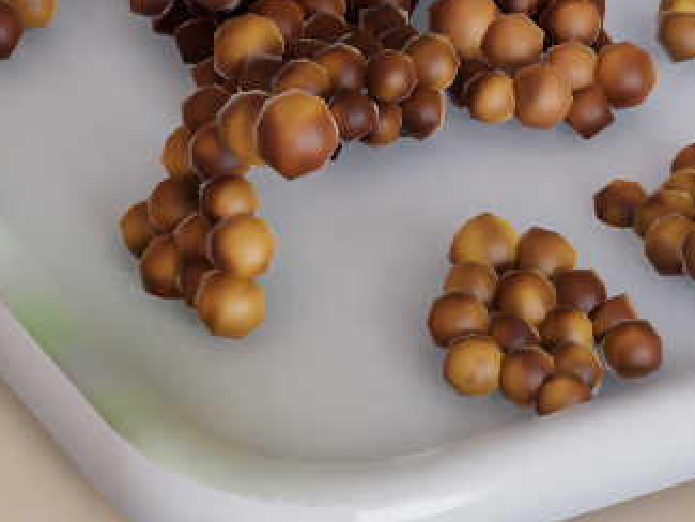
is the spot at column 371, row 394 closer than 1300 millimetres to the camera yes
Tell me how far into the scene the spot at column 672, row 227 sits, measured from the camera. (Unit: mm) 573 millimetres
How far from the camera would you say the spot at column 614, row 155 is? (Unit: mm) 595 millimetres
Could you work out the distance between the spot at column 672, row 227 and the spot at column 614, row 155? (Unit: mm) 23 millimetres
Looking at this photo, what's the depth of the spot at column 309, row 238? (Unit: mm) 579 millimetres
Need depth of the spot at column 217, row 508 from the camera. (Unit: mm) 537 millimetres
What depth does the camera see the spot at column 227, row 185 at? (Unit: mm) 562 millimetres
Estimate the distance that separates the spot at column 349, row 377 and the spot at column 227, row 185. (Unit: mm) 24 millimetres
